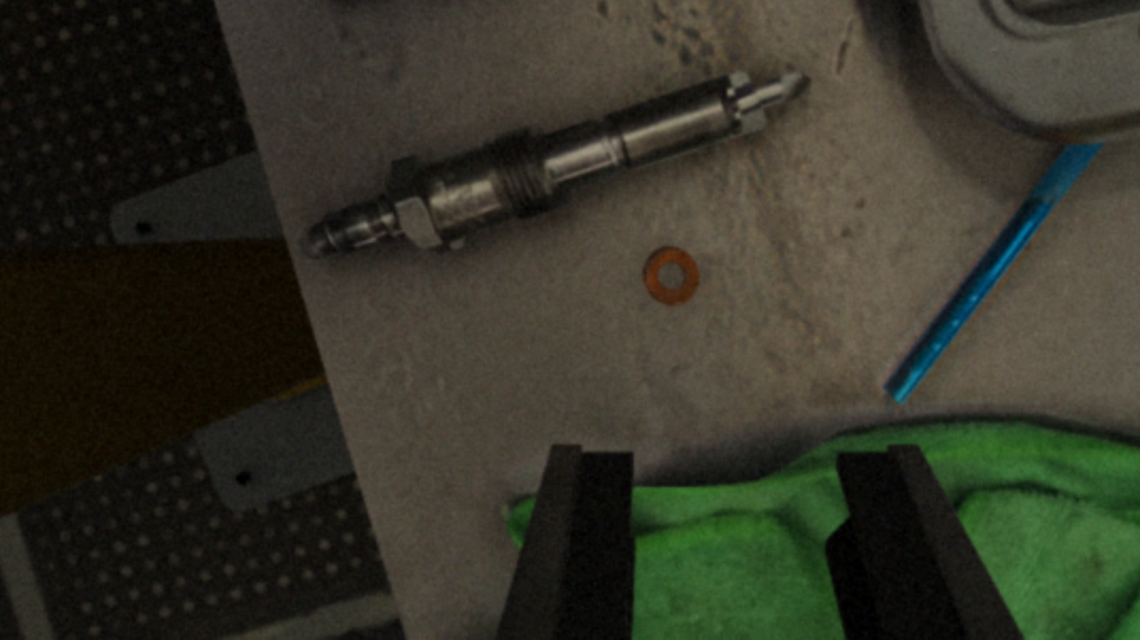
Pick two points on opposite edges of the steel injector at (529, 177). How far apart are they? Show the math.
True size: about 12.4 cm
Endpoints: (298, 238), (765, 115)
Size in the image = sqrt((765 - 298)^2 + (238 - 115)^2) = 483 px
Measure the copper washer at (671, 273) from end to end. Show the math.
True size: about 1.6 cm
Endpoints: (671, 247), (671, 306)
Size in the image = 306 - 247 = 59 px
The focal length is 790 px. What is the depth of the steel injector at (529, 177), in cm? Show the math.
Depth = focal length * true size / size in the image = 790 * 12.4 / 483 = 20.3 cm
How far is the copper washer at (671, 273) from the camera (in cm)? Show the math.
Depth = focal length * true size / size in the image = 790 * 1.6 / 59 = 21.4 cm
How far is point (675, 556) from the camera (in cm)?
20.6
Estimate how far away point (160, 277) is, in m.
0.63
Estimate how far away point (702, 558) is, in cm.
20.8
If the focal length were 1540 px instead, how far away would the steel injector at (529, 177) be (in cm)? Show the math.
Depth = focal length * true size / size in the image = 1540 * 12.4 / 483 = 39.5 cm
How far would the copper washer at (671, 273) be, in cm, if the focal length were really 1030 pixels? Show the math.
Depth = focal length * true size / size in the image = 1030 * 1.6 / 59 = 27.9 cm
